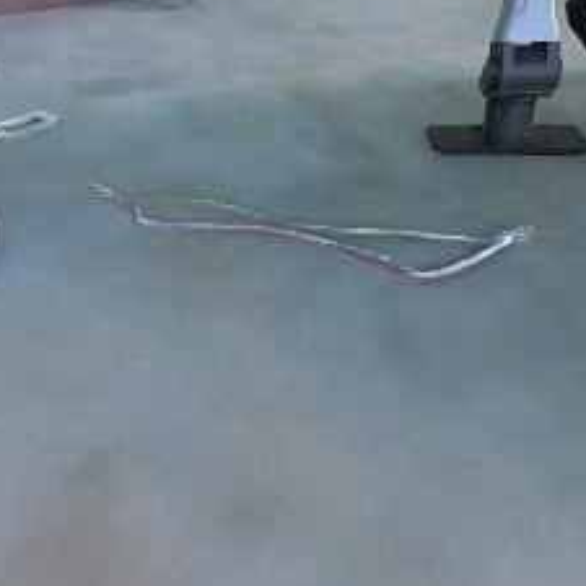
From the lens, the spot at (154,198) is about 90.0 centimeters away.
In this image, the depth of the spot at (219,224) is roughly 85.6 centimeters.
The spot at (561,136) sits 104.7 centimeters from the camera.
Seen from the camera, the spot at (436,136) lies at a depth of 104.2 centimeters.
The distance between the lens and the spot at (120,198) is 90.0 centimeters.
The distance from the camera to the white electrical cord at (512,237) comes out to 85.7 centimeters.
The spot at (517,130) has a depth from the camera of 101.1 centimeters.
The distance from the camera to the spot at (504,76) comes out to 94.2 centimeters.
